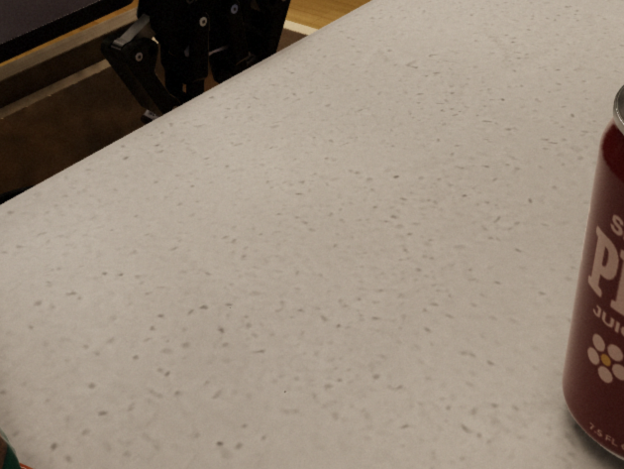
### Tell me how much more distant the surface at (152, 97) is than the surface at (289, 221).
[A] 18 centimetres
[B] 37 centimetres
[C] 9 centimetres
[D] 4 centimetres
A

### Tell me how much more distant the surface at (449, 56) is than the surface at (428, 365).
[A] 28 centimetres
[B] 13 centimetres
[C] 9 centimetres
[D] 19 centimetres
D

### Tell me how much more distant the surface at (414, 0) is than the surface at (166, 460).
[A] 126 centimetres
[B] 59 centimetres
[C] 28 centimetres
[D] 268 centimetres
C

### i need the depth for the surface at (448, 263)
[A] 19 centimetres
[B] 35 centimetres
B

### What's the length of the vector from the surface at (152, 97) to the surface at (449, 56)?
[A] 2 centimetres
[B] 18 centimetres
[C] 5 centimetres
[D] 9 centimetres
B

